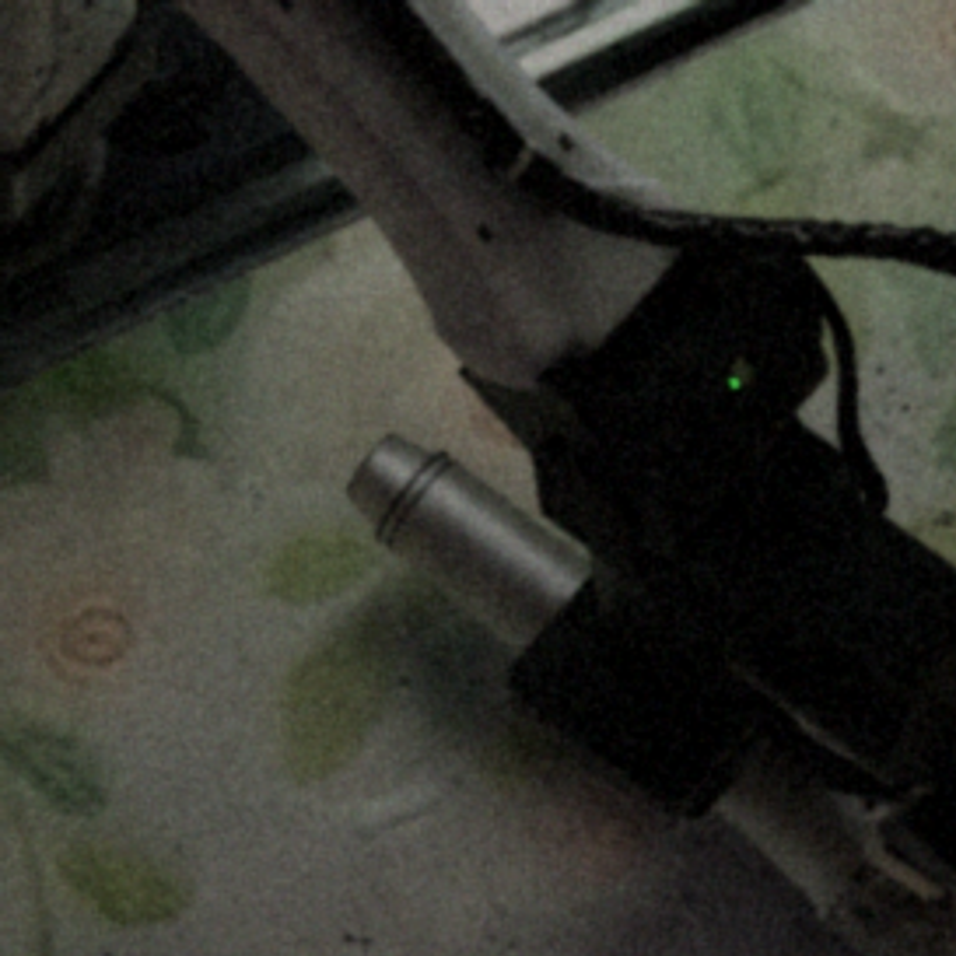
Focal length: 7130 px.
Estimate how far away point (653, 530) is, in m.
1.939
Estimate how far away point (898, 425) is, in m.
2.244
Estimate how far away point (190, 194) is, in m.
2.248
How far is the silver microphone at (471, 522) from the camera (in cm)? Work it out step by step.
True size ≈ 3.4 cm
Edges: (427, 578), (496, 492)
Apparent size = √((496 - 427)² + (578 - 492)²) = 110 px
Depth = focal length × true size / apparent size = 7130 × 3.4 / 110 = 220.4 cm
